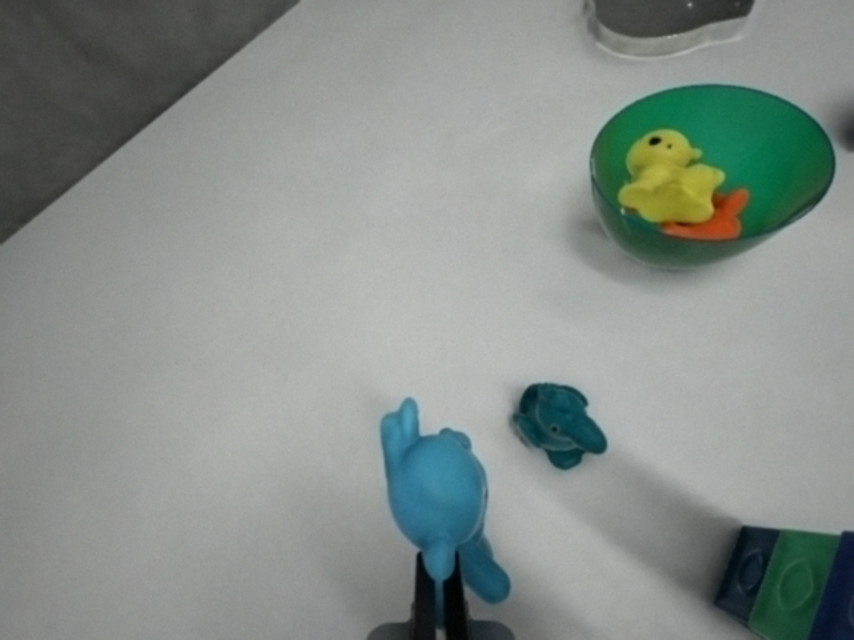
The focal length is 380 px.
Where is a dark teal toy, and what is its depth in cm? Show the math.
Location: (547, 410)
Edge pixels: (536, 384), (577, 465)
Size in the image = √((577 − 536)² + (465 − 384)²) = 91 px
Physical size ≈ 6.5 cm
Distance from the camera = focal length × physical size / size in the image = 380 × 6.5 / 91 = 27.1 cm
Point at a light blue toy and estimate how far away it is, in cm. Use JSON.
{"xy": [433, 470], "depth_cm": 13.3}
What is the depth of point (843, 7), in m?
0.408
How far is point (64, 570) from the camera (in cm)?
35.3
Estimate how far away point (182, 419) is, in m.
0.392
